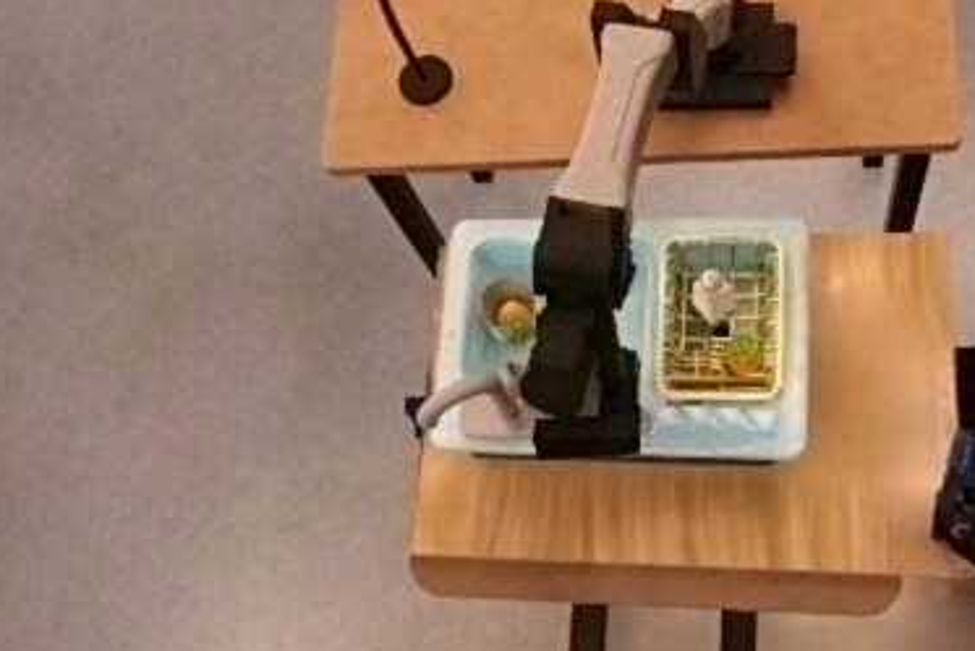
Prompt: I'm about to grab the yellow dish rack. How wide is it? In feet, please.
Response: 0.4 ft

